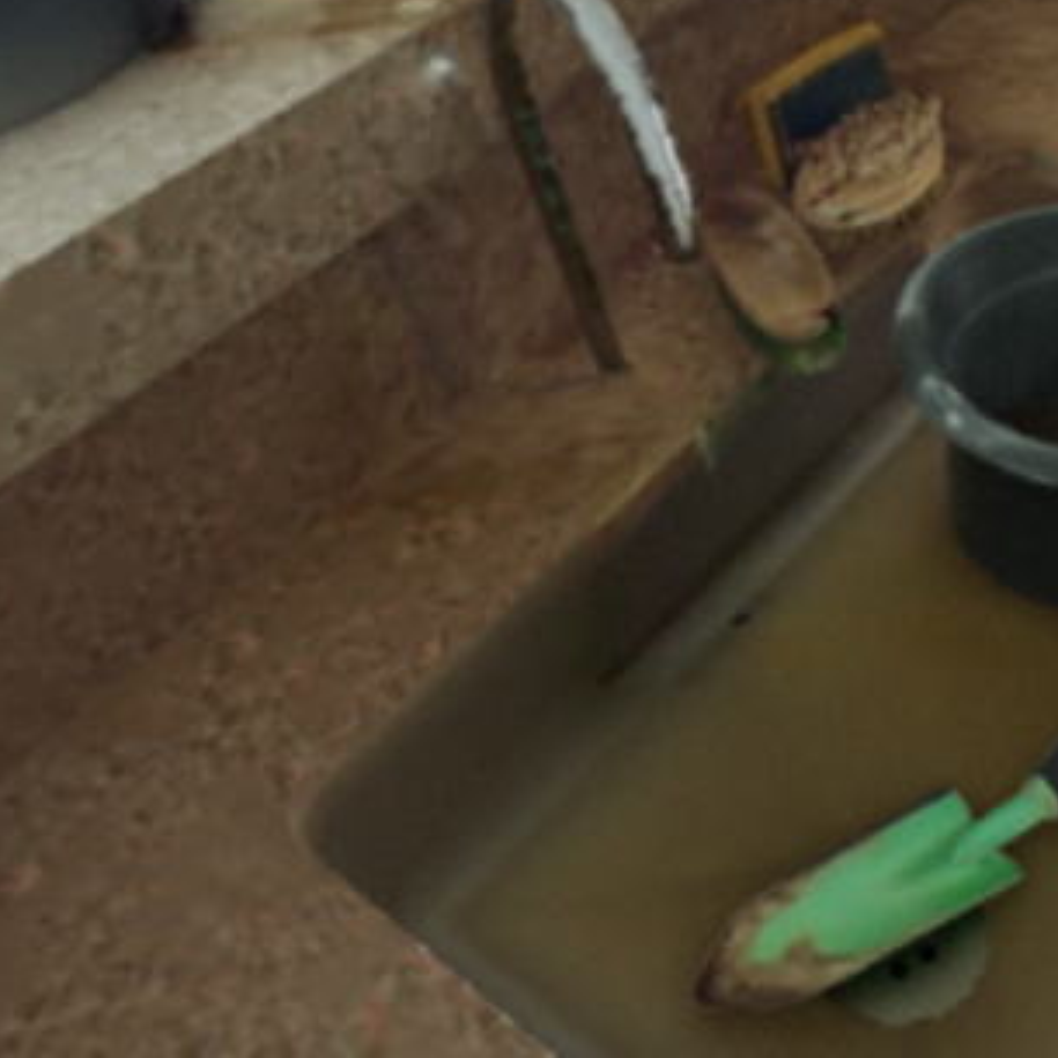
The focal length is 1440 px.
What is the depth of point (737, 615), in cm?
76.5
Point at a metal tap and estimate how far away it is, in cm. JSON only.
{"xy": [546, 192], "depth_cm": 64.7}
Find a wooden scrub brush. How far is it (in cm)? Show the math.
Position in the image: (751, 251)
Opposite edges: (725, 303), (822, 254)
Size in pixels = √((822 − 725)² + (303 − 254)²) = 109 px
Physical size ≈ 5.9 cm
Depth = focal length × physical size ÷ size in pixels = 1440 × 5.9 ÷ 109 = 77.9 cm
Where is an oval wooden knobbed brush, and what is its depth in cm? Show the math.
Position in the image: (896, 171)
Opposite edges: (839, 122), (918, 219)
Size in pixels = √((918 − 839)² + (219 − 122)²) = 125 px
Physical size ≈ 7.0 cm
Depth = focal length × physical size ÷ size in pixels = 1440 × 7.0 ÷ 125 = 80.6 cm
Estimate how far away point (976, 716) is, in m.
0.707
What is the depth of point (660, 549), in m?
0.748
